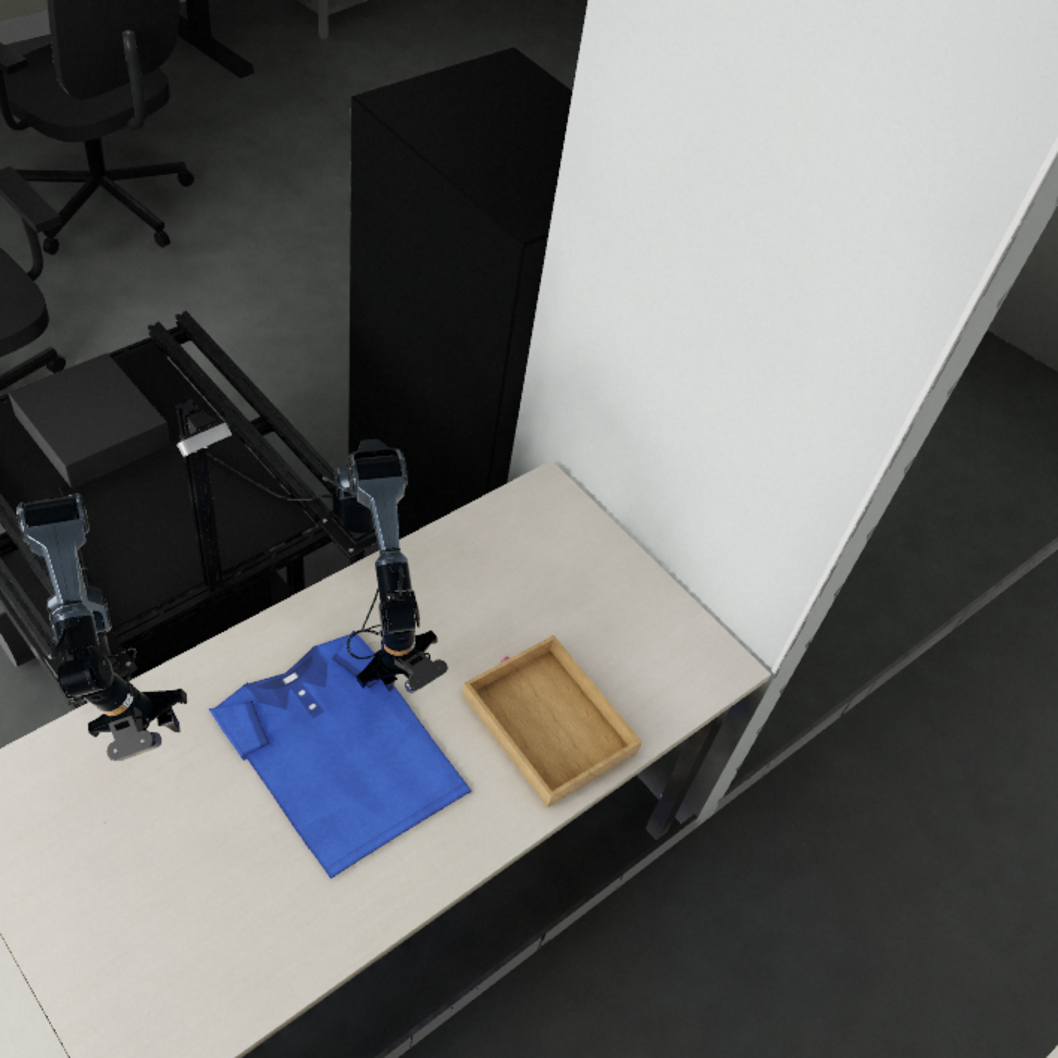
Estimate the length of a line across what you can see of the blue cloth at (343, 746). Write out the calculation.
Real size ≈ 30.2 cm
Edges: (274, 797), (406, 701)
Size in pixels = √((406 - 274)² + (797 - 701)²) = 163 px
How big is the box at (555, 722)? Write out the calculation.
Real size ≈ 29.2 cm
Edges: (505, 656), (596, 776)
Size in pixels = √((596 - 505)² + (776 - 656)²) = 151 px
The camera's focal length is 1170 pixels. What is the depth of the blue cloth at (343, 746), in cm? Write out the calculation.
Depth = focal length · real size / size in pixels = 1170 · 30.2 / 163 = 216.8 cm
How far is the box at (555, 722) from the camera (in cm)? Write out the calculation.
Depth = focal length · real size / size in pixels = 1170 · 29.2 / 151 = 226.3 cm
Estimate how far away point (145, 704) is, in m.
1.85
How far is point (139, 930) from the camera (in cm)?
188.1
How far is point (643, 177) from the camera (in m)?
2.01
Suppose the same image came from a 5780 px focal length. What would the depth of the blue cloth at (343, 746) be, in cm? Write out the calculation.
Depth = focal length · real size / size in pixels = 5780 · 30.2 / 163 = 1070.9 cm
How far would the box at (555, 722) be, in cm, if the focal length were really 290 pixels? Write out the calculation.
Depth = focal length · real size / size in pixels = 290 · 29.2 / 151 = 56.1 cm
